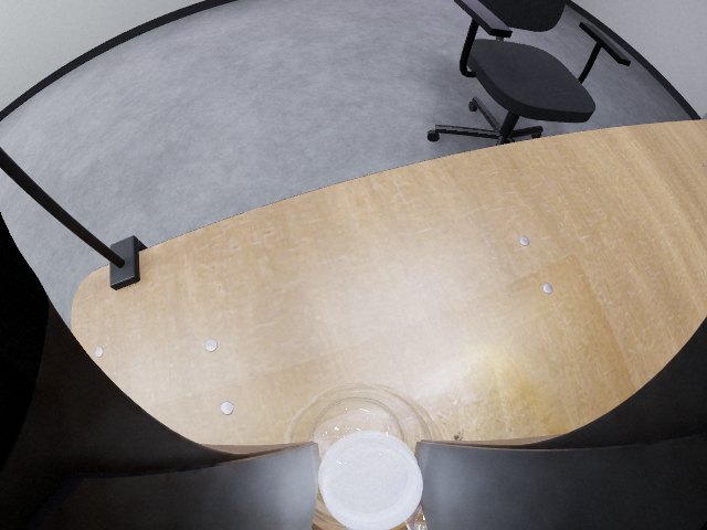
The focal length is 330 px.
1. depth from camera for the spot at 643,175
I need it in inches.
The spot at 643,175 sits about 16.2 in away.
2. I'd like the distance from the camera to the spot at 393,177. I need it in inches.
It's 15.0 in away.
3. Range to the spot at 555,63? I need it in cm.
That's 99.5 cm.
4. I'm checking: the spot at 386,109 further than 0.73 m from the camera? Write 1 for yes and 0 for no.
1
